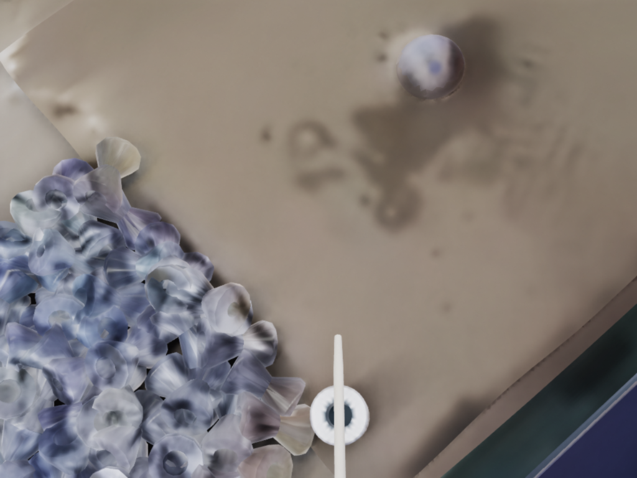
### How far off is the thin white rod at (341,434) from whoever took this picture? Reply in plain English.
Depth: 12.0 cm.

### What's the z-distance of the spot at (422,456) from the camera? Reply in plain English.
The depth is 15.8 cm.

### How distant is the spot at (422,456) from the thin white rod at (341,434)? Reply in plain English.
Close to 4.7 cm.

### Not the pixel distance, the real one: how far is the spot at (320,278) from the spot at (95,295)? Reply in plain English.
My estimate is 5.8 cm.

### Report the depth value at the spot at (95,295). Reply in plain English.
The depth is 16.0 cm.

### Say the depth of the spot at (44,216). Reply in plain English.
I'd say 17.1 cm.

